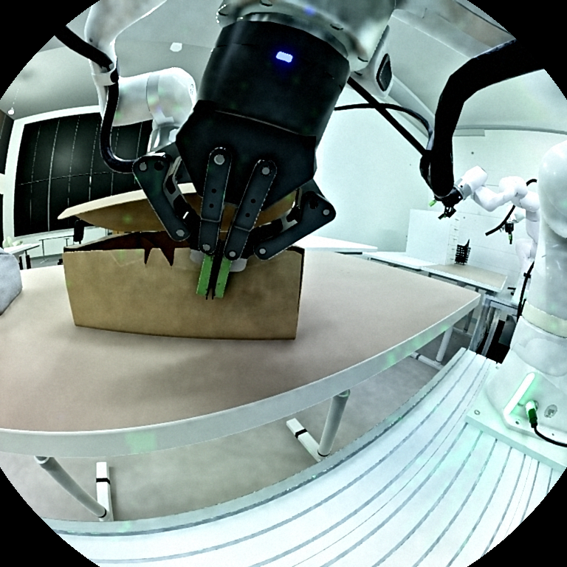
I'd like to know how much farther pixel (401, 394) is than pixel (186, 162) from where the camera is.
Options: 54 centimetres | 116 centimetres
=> 116 centimetres
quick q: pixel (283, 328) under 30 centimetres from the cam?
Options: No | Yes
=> Yes
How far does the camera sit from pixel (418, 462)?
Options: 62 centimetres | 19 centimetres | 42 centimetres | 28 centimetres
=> 19 centimetres
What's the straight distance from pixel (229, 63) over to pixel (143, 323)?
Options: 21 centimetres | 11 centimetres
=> 21 centimetres
